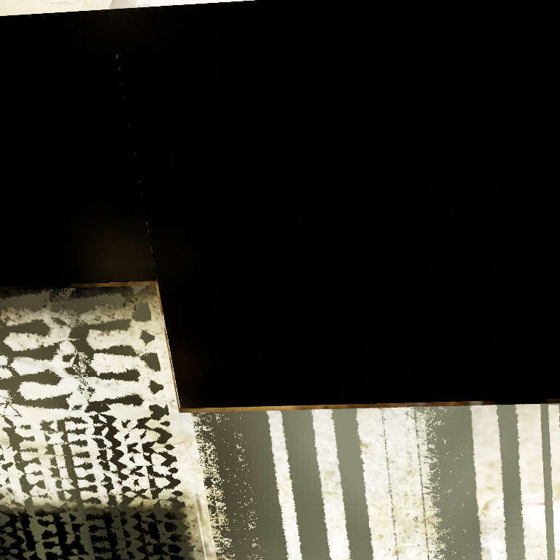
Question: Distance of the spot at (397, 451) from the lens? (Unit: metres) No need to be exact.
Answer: 4.4 metres.

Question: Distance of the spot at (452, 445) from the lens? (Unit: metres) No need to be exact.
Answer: 4.3 metres.

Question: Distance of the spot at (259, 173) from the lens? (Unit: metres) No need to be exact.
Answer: 4.0 metres.

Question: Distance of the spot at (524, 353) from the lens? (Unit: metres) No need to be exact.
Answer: 4.2 metres.

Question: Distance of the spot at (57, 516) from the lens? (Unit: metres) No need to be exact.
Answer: 4.6 metres.

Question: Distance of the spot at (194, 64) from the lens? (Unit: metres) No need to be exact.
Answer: 3.9 metres.

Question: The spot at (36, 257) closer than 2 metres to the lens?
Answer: No.

